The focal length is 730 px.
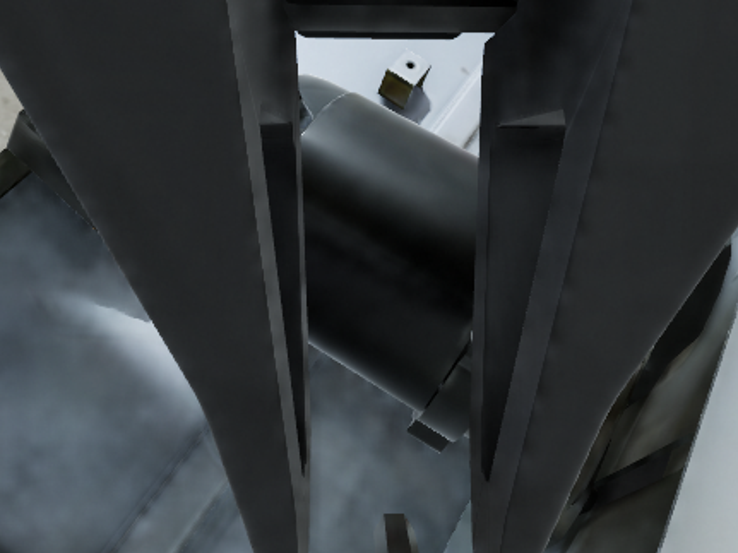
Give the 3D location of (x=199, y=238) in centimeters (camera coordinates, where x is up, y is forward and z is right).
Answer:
(0.3, 6.1, -1.4)

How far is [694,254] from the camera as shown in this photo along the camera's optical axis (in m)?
0.06

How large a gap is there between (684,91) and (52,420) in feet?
1.08

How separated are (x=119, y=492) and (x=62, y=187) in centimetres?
14.7

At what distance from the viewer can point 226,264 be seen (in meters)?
0.06

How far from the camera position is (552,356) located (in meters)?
0.07

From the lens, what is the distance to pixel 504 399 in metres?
0.10

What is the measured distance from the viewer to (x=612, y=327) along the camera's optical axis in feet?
0.21

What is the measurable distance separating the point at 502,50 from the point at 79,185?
63 millimetres

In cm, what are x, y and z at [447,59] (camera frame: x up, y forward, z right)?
(14.9, 50.6, 5.4)

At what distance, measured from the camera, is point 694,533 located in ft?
0.44

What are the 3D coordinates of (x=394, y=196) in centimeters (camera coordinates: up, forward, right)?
(3.0, 27.3, 0.9)

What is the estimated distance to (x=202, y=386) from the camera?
2.70 inches

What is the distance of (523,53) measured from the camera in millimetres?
86

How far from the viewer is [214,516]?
32.4 centimetres

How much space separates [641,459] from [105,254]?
273mm
